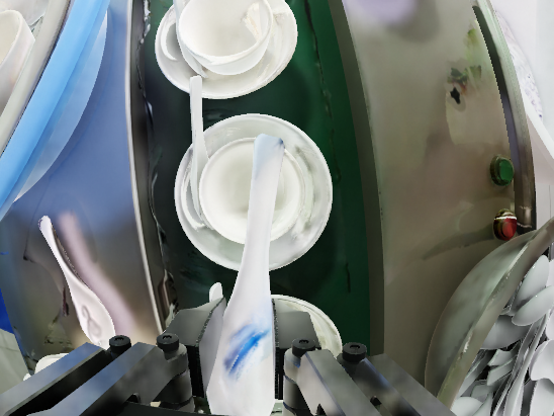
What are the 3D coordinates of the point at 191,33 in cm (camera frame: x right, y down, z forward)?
(-6.8, -14.2, 20.3)

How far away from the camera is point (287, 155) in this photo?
19.0cm

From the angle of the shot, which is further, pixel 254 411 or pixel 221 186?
pixel 221 186

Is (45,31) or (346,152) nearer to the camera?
(45,31)

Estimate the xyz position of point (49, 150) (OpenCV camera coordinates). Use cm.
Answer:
(-15.6, -4.0, 15.6)

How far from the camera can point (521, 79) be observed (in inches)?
34.22

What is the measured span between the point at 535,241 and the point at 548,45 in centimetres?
134.9

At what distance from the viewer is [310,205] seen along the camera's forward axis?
23.0 cm

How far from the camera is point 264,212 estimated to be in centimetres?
14.0

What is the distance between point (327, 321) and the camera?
8.39 inches

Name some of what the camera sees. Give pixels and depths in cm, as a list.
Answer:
- cup (235, 31): 23.1 cm
- blue plastic basin (56, 90): 11.1 cm
- white spoon (85, 301): 21.2 cm

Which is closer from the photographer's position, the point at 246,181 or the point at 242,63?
the point at 242,63

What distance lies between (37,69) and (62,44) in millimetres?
25

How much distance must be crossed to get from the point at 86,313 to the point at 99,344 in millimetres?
30

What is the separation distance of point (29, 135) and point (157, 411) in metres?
0.145

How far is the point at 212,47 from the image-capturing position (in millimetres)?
232

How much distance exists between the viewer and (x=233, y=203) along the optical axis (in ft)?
0.780

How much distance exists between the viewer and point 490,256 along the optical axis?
0.182 metres
